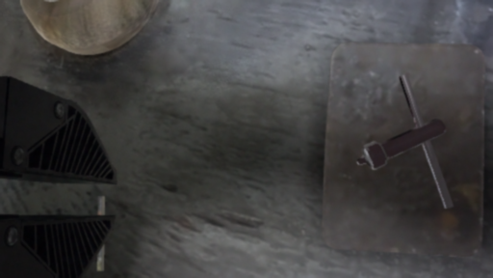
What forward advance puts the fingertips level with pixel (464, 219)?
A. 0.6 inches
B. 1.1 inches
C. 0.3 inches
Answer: B
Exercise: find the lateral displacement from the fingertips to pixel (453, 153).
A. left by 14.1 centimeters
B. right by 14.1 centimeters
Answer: B
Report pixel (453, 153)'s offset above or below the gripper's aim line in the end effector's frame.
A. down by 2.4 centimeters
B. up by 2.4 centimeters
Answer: B
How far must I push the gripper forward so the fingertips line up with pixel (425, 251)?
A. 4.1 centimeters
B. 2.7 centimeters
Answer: B
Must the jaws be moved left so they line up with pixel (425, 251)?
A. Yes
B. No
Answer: B
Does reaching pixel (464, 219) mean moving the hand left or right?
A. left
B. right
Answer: B
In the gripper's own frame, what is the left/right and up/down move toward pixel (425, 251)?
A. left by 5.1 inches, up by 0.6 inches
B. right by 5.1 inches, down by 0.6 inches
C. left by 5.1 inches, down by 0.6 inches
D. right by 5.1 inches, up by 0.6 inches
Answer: B
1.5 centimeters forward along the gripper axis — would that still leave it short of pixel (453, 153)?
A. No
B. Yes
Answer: B
